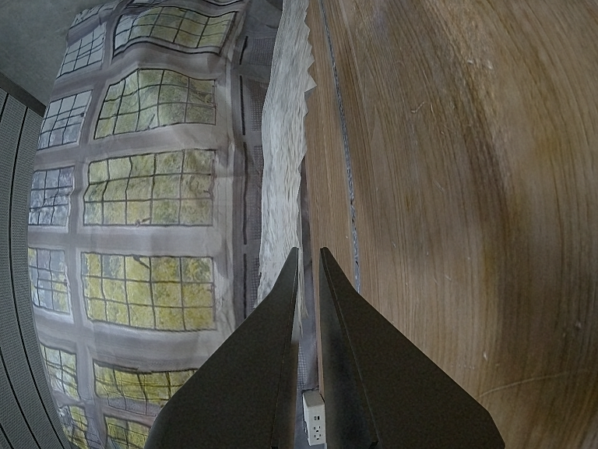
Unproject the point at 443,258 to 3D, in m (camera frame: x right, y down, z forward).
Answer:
(0.110, 0.026, 0.180)

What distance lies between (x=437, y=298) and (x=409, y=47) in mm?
219

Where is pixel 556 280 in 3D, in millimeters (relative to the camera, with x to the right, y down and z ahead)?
(128, 28, 85)

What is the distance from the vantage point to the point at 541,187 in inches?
3.70

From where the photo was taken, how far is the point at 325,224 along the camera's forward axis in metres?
0.490

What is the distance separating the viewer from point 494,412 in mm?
109

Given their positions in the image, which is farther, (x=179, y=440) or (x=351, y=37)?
(x=351, y=37)

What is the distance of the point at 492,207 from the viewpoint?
0.131m

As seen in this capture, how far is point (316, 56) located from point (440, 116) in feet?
1.331

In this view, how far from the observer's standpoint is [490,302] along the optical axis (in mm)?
131

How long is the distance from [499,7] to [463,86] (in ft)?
0.209

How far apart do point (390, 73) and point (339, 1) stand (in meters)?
0.226

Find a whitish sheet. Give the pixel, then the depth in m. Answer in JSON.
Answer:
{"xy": [290, 135], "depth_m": 0.125}

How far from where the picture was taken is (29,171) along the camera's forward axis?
0.977 meters

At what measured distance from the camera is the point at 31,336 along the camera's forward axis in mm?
869

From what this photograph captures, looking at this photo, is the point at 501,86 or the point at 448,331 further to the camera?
the point at 448,331

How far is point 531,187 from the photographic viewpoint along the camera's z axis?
0.330 ft

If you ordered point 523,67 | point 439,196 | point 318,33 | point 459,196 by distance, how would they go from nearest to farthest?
1. point 523,67
2. point 459,196
3. point 439,196
4. point 318,33
